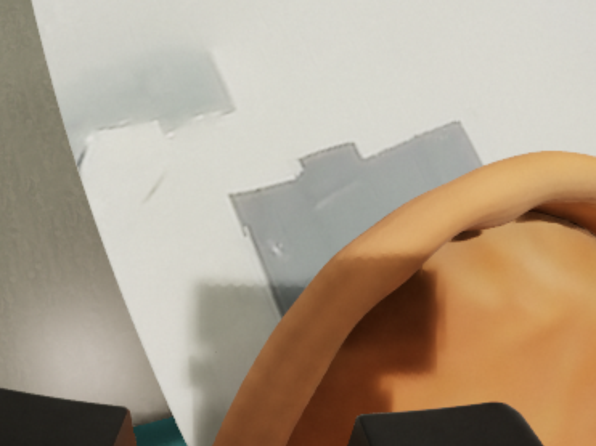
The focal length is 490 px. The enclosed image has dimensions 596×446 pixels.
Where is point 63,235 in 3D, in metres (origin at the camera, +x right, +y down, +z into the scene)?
(-0.500, 0.035, 0.966)

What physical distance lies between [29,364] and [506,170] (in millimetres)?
1015

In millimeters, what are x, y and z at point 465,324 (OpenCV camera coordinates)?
(57, 36, 160)

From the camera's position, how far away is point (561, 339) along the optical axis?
166 millimetres

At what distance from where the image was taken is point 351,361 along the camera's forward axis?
153 millimetres

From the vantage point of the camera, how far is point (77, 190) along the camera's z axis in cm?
100.0

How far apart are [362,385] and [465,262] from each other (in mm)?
53

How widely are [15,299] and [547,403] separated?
3.310ft

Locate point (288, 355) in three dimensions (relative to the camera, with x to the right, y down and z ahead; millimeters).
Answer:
(-2, 30, 108)

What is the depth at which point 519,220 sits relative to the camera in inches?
6.58

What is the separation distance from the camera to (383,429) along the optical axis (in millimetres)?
48

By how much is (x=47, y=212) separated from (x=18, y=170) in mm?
123

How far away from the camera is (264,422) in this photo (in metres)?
0.10

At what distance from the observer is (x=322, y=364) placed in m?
0.11

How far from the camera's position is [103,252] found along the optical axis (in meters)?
0.98

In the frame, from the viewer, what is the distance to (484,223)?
0.13 m

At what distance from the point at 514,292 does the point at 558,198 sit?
0.156 feet
